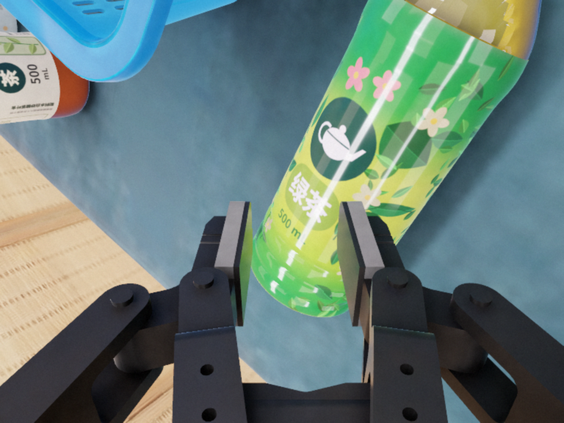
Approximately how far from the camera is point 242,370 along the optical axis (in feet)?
3.381

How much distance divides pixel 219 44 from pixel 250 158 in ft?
0.243

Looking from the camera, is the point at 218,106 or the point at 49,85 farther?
the point at 49,85

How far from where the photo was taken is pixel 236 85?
0.900ft

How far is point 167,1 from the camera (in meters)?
0.158

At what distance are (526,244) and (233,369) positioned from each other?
18.0 cm

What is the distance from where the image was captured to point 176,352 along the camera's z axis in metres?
0.082

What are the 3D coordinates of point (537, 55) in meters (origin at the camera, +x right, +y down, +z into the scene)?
(0.108, -0.066, 0.183)

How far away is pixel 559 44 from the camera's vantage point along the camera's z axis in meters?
0.178

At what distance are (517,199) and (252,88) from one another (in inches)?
6.34

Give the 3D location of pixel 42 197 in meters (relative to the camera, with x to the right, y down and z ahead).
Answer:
(-0.612, -0.035, 1.103)

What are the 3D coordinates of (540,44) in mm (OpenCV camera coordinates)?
(108, -70, 181)

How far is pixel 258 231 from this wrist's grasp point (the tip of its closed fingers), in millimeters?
86

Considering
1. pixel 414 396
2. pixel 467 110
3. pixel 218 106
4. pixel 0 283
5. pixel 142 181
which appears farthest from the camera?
pixel 0 283

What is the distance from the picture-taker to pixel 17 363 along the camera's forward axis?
83.0cm

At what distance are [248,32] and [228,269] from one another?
0.621ft

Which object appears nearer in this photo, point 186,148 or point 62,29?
point 62,29

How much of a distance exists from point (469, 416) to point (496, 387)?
175 millimetres

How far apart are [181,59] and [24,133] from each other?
0.242 meters

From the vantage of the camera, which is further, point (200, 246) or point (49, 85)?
point (49, 85)

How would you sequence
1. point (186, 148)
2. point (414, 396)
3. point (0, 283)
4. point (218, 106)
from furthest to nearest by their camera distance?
point (0, 283) > point (186, 148) > point (218, 106) > point (414, 396)

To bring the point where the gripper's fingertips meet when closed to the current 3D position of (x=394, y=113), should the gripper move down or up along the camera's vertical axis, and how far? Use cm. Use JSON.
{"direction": "up", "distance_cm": 4.4}

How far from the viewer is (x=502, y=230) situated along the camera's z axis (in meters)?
0.211

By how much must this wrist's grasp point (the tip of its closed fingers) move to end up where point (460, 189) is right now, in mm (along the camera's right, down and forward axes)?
(85, -19, 71)

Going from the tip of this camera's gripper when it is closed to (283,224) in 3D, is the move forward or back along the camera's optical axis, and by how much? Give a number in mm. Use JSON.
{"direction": "forward", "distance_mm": 59}

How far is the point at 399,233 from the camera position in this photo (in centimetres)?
19.7

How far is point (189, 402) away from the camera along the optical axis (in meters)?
0.073
